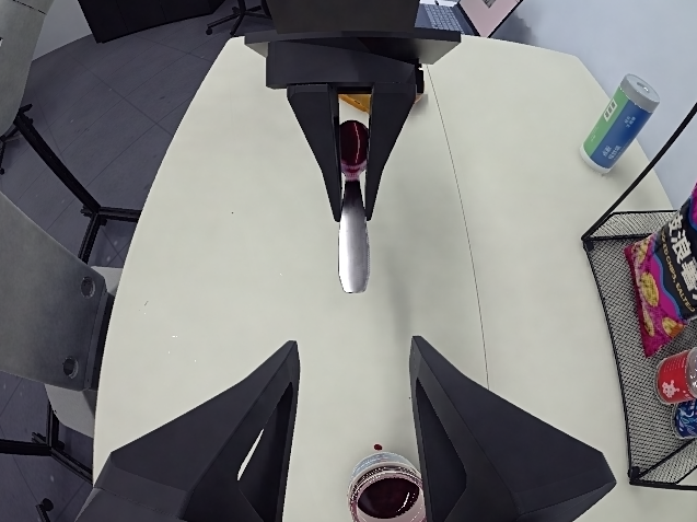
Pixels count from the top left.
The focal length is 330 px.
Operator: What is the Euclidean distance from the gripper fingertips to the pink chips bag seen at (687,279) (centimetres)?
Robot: It measures 31.2 centimetres.
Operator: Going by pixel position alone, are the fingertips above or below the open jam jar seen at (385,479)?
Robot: The fingertips appear above the open jam jar seen at (385,479) in the photo.
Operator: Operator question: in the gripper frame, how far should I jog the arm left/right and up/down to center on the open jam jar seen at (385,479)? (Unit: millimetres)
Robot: It's 22 millimetres to the right and 181 millimetres down in the gripper's frame.
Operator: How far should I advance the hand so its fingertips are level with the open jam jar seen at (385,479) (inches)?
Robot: 1.3 inches or so.
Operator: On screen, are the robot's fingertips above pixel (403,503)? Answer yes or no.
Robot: Yes.
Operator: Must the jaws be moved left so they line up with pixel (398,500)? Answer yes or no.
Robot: No
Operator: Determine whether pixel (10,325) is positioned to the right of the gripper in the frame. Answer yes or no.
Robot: No
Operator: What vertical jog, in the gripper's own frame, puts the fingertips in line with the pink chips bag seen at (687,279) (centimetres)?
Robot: The gripper's vertical error to the pink chips bag seen at (687,279), expressed in its own frame, is 3.4 centimetres down.
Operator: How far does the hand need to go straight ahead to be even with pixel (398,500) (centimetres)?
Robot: Roughly 1.8 centimetres.
